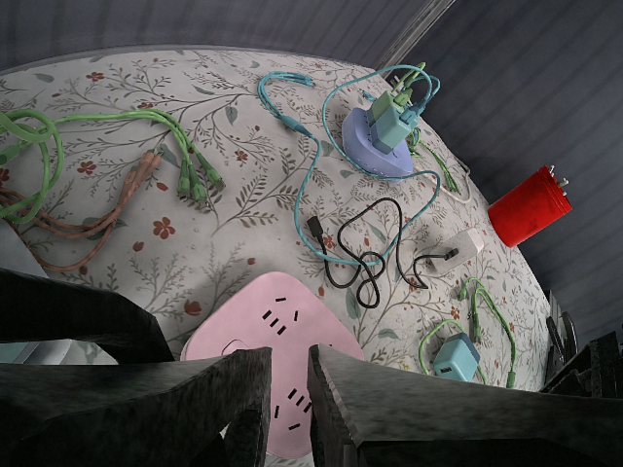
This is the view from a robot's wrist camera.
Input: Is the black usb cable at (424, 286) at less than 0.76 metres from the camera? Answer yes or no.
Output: Yes.
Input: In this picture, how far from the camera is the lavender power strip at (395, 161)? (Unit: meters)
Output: Approx. 0.357 metres.
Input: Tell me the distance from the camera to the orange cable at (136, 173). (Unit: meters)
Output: Approx. 0.191 metres.
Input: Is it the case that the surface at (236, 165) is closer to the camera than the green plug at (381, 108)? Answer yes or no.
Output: Yes.
